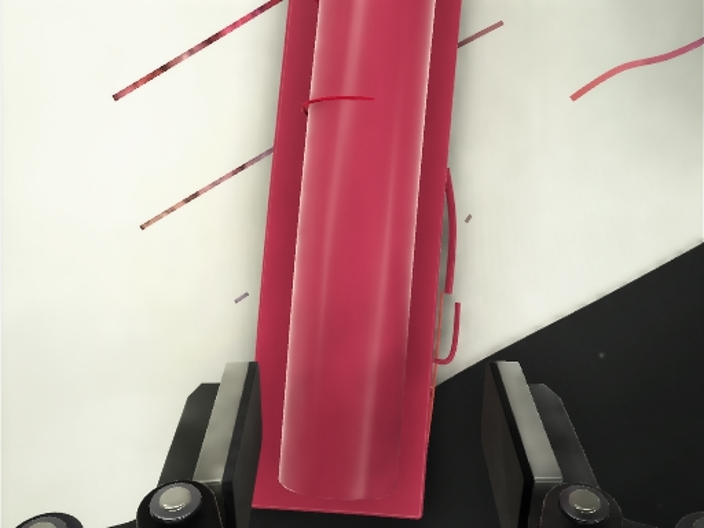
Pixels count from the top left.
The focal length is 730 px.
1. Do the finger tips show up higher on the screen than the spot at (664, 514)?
Yes
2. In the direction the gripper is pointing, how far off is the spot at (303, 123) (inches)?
1.9 in
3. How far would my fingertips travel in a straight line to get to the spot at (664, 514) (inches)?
3.4 in
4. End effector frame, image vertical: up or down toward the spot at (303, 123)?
Up
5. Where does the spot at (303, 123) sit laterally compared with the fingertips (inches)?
Left 0.7 in
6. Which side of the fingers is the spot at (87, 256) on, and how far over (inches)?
Left 2.9 in
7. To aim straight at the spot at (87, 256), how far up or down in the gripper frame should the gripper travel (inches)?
Up 0.5 in
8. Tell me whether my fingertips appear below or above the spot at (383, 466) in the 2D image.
Above
